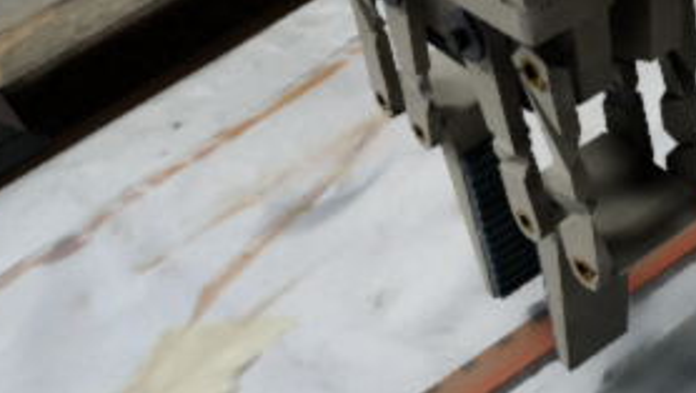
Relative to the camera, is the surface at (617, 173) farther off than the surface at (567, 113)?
Yes.

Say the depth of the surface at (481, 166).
Estimated at 20.8 centimeters.

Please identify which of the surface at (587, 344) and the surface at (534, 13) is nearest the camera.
The surface at (534, 13), I think.

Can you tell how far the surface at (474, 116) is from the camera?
It's 20.1 centimeters away.

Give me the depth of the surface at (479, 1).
13.0 centimeters.

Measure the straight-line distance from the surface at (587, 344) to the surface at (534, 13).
Looks like 11.6 centimeters.

